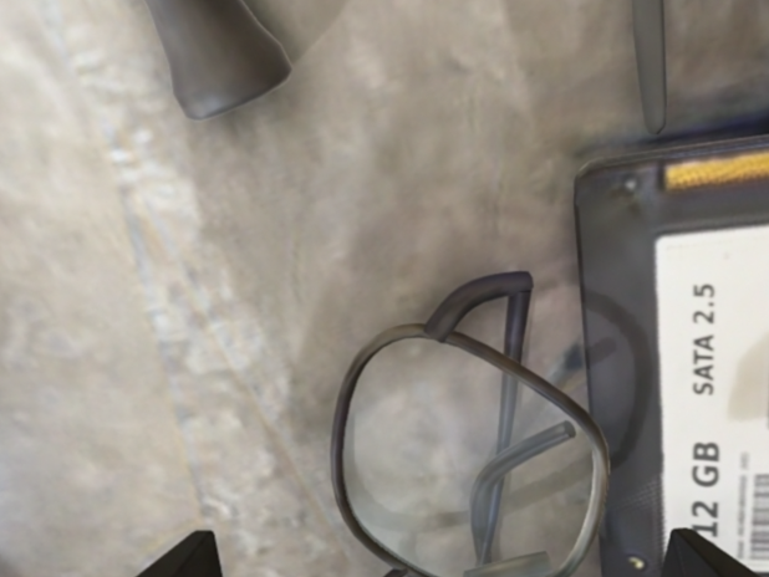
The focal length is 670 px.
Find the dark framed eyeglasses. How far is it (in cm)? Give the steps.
Location: (484, 489)
Endpoints: (358, 540), (592, 545)
Span in pixels = √((592 − 358)² + (545 − 540)²) = 234 px
True span ≈ 4.3 cm
Distance from the camera = focal length × true span ÷ span in pixels = 670 × 4.3 ÷ 234 = 12.3 cm
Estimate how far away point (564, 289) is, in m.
0.118
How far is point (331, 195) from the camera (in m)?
0.101
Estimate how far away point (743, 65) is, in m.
0.106
